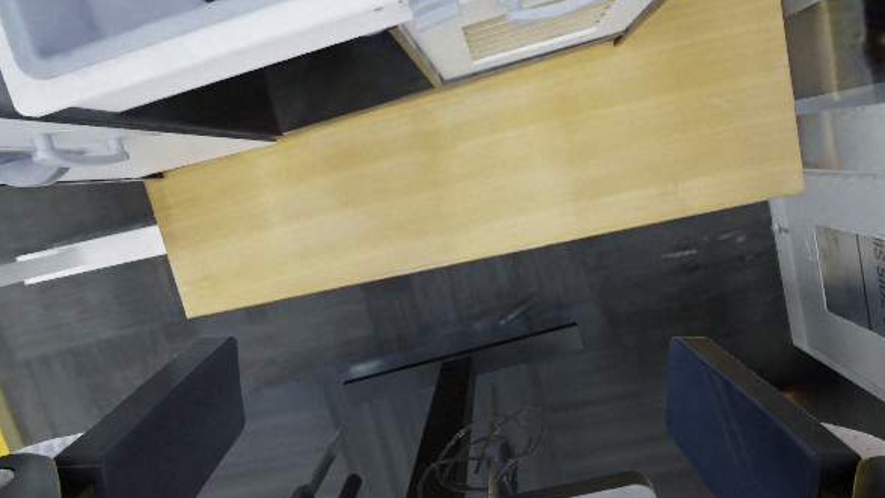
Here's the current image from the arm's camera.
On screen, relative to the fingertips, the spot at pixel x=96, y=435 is lower.
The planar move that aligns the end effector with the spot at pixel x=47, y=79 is 0.309m to the left and 0.090m up.
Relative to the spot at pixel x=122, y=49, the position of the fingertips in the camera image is lower.
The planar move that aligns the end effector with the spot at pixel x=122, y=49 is 0.245m to the left and 0.111m up.
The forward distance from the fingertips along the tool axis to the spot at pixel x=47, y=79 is 0.261m.
